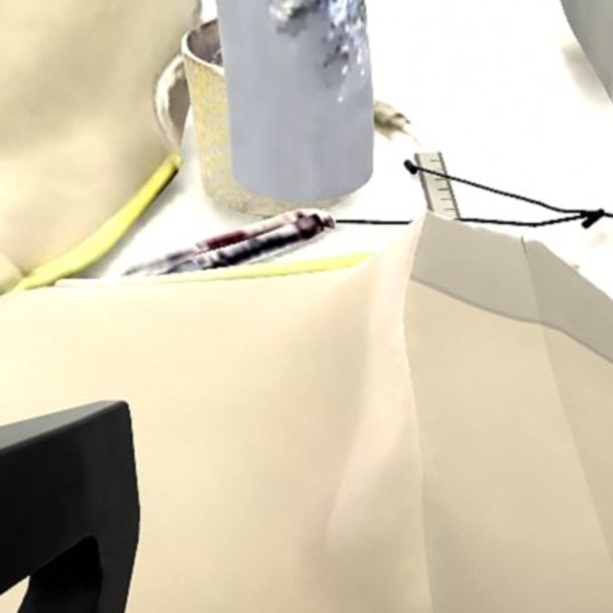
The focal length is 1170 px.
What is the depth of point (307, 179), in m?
0.314
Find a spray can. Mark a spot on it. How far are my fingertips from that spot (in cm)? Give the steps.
Where the fingertips would meet: pixel (463, 449), depth ≈ 11.2 cm
Spray can: pixel (296, 107), depth ≈ 30.2 cm
Forward = object depth - fingertip depth = 30.2 - 11.2 = 19.0 cm
Right of the fingertips ≈ -3.2 cm
Down from the fingertips ≈ -6.4 cm
Total distance = √(forward² + right² + down²) = √(19.0² + (-3.2)² + (-6.4)²) = 20.3 cm
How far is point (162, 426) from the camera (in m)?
0.425
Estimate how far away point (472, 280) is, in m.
0.449
